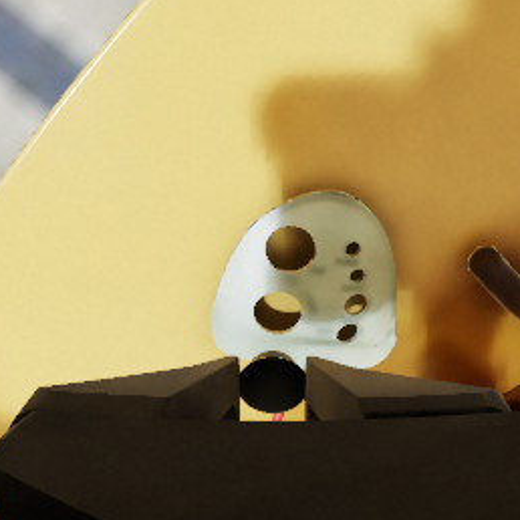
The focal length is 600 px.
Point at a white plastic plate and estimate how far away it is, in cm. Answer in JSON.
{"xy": [315, 337], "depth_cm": 18.6}
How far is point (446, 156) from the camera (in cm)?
17.3
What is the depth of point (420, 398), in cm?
6.8
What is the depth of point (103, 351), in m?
0.195
